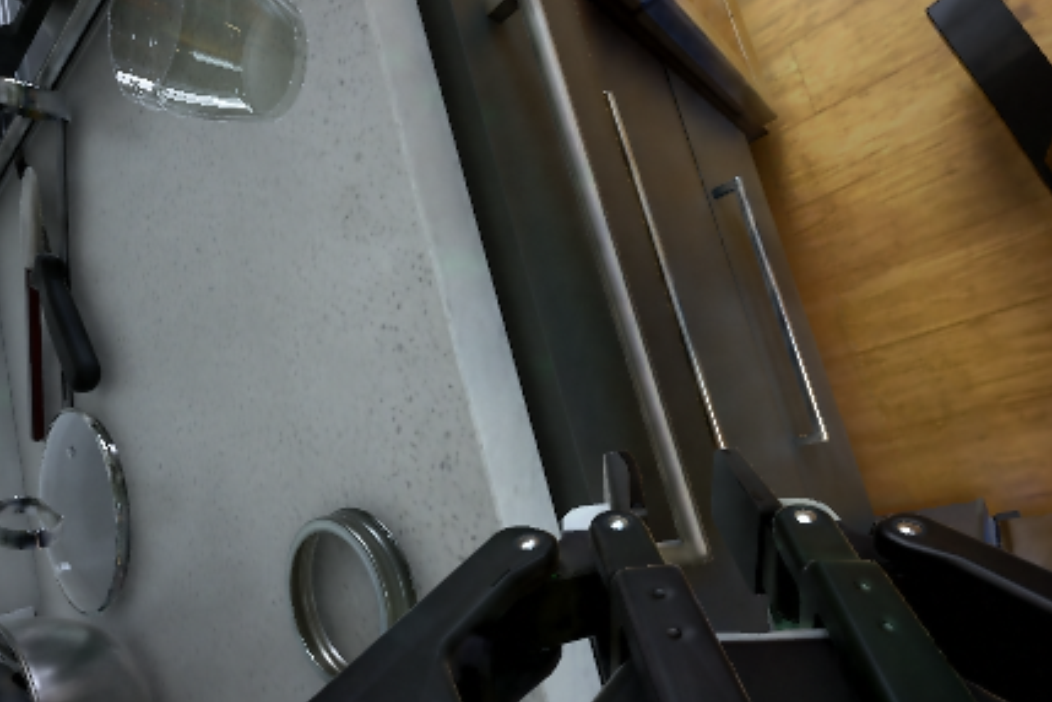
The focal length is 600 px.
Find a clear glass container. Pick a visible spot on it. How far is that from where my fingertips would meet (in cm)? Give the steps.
Where the fingertips would meet: pixel (669, 482), depth ≈ 16.9 cm
Clear glass container: pixel (219, 67), depth ≈ 28.0 cm
Forward = object depth - fingertip depth = 28.0 - 16.9 = 11.1 cm
Right of the fingertips ≈ -19.3 cm
Down from the fingertips ≈ -17.1 cm
Total distance = √(forward² + right² + down²) = √(11.1² + (-19.3)² + (-17.1)²) = 28.1 cm
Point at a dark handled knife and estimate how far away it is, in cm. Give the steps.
Pixel: (35, 246)
Opposite edges: (31, 167), (31, 438)
Size in pixels = 438 - 167 = 271 px
Real size ≈ 24.9 cm
Depth = focal length · real size / size in pixels = 600 · 24.9 / 271 = 55.1 cm
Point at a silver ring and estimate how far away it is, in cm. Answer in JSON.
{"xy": [300, 609], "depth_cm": 32.5}
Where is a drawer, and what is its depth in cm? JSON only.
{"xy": [810, 401], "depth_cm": 69.8}
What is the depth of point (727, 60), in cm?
80.3
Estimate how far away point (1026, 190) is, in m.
0.868
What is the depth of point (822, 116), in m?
1.016
